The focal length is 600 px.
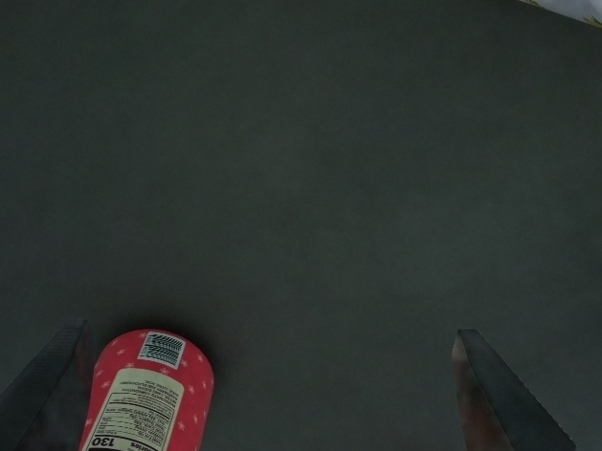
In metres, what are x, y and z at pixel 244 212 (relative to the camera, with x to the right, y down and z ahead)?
(-0.028, -0.006, 0.301)

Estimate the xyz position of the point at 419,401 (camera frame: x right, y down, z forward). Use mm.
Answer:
(70, 103, 352)

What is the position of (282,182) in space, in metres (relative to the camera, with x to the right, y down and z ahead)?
(-0.009, -0.021, 0.293)

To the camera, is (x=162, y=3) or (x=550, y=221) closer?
(x=162, y=3)

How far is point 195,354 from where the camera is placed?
323 mm

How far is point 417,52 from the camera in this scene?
26.4cm

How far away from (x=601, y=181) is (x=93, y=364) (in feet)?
0.82

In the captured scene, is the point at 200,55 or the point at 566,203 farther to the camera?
the point at 566,203

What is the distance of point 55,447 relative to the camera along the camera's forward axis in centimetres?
11.6

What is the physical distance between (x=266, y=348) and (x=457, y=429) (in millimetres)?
128

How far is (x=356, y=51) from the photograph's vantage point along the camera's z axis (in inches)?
10.43

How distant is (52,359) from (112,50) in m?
0.18

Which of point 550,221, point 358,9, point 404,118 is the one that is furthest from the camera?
point 550,221

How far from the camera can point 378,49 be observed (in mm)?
264

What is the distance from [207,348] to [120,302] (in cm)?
5.5

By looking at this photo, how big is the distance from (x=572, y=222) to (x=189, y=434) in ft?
0.70

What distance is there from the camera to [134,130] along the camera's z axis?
0.930ft

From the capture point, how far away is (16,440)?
103mm

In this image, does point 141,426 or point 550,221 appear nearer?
point 141,426

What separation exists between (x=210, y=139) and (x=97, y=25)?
0.228 ft

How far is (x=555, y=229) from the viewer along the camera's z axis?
300 millimetres

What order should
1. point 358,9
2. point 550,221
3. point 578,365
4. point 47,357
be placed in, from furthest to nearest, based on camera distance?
point 578,365 > point 550,221 > point 358,9 > point 47,357

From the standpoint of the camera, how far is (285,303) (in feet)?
1.06
